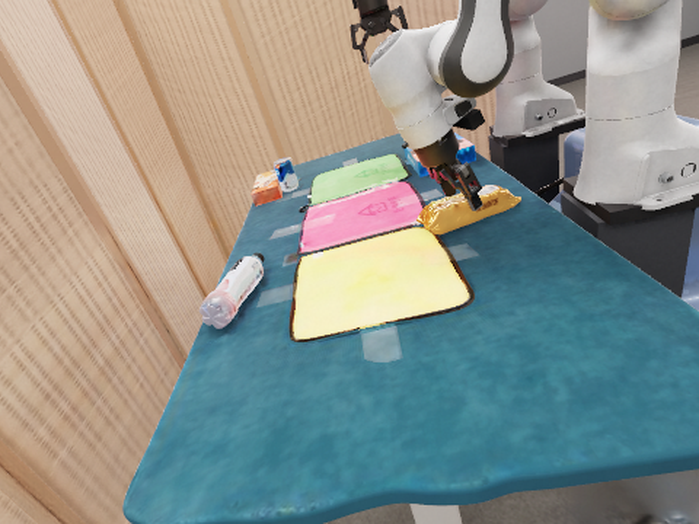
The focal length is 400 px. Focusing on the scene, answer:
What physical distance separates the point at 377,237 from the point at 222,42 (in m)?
1.39

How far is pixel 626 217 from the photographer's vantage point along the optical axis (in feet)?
2.31

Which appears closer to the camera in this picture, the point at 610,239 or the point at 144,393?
the point at 610,239

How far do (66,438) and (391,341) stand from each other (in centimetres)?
93.3

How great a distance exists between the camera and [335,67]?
5.919 feet

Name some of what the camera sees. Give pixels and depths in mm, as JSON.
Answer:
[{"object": "orange snack box", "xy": [270, 185], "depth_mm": 1307}, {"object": "gold snack package", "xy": [440, 214], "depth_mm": 799}, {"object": "yellow cloth", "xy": [354, 293], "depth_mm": 713}, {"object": "plastic bottle", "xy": [217, 316], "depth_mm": 698}, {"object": "pink cloth", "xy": [377, 203], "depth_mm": 1040}, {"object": "green cloth", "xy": [366, 169], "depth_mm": 1307}]

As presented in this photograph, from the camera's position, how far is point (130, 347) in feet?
3.69

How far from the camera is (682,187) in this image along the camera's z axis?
2.310 feet

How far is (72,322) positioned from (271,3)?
1478mm

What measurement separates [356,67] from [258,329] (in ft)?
4.94

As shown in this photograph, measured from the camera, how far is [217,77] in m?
1.77

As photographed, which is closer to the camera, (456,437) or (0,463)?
(456,437)

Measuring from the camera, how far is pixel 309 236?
0.97 m

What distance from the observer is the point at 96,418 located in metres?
1.03

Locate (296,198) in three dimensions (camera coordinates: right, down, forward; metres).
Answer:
(-0.174, -0.201, 1.255)

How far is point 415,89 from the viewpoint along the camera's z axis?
2.179ft

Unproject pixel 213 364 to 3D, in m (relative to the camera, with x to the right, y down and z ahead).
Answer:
(-0.227, 0.170, 0.639)

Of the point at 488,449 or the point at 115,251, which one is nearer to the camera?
the point at 488,449
